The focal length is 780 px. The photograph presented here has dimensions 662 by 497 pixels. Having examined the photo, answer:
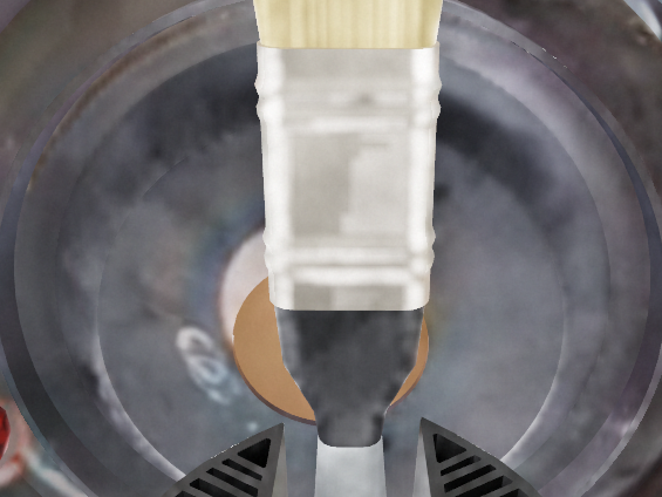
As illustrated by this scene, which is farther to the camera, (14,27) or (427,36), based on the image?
(14,27)

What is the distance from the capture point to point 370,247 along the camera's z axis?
9.9 centimetres

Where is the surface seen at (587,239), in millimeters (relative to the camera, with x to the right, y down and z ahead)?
(45, -2, 137)

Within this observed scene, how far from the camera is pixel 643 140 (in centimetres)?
13.1

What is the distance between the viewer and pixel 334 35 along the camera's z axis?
8.9 centimetres

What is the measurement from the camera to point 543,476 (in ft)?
0.53

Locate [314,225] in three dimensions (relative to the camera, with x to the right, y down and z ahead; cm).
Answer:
(-0.2, -0.3, 9.8)

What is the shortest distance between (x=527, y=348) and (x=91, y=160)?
83 millimetres

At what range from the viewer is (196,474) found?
0.356 ft

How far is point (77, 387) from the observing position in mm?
158

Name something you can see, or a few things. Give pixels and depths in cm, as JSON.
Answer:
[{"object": "paintbrush", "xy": [359, 67], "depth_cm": 8.9}]

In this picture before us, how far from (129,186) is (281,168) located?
46mm

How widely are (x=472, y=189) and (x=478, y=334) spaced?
0.088 ft

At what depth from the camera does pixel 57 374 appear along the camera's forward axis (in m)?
0.16

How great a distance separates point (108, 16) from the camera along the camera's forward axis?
127 mm

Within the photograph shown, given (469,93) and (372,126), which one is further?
(469,93)

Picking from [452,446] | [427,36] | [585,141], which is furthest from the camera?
[585,141]

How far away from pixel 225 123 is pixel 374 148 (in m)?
0.04
